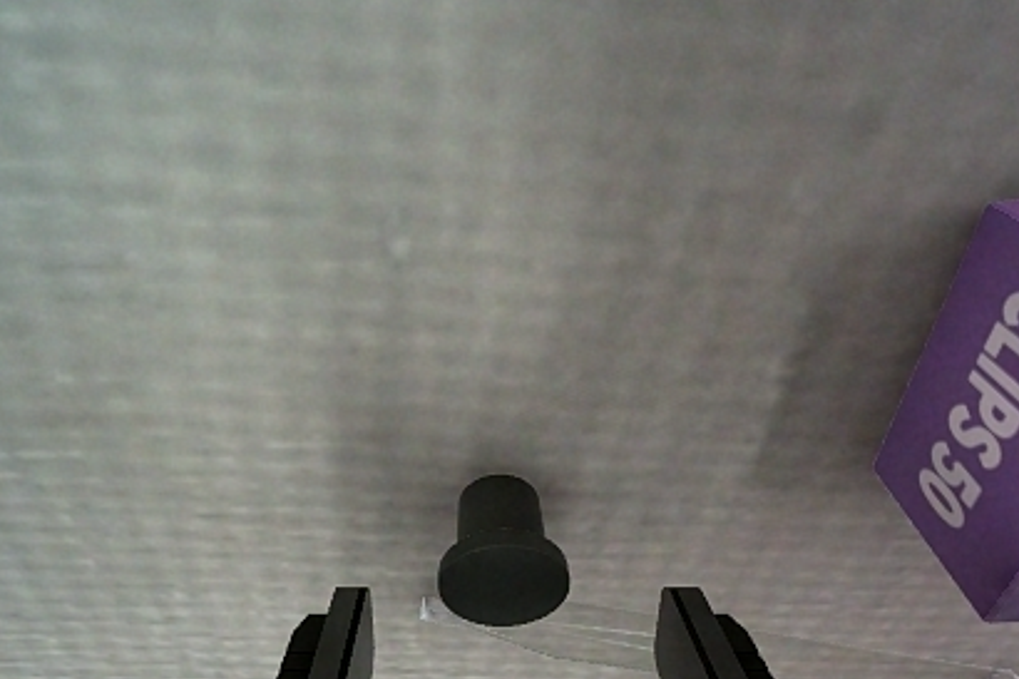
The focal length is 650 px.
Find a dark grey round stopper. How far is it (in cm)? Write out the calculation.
Location: (508, 593)
Opposite edges: (503, 475), (503, 626)
Size in the image = 626 − 475 = 151 px
Actual size ≈ 3.6 cm
Depth = focal length × actual size / size in the image = 650 × 3.6 / 151 = 15.5 cm
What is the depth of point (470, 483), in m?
0.165
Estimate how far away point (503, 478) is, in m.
0.162
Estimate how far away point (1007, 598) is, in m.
0.123
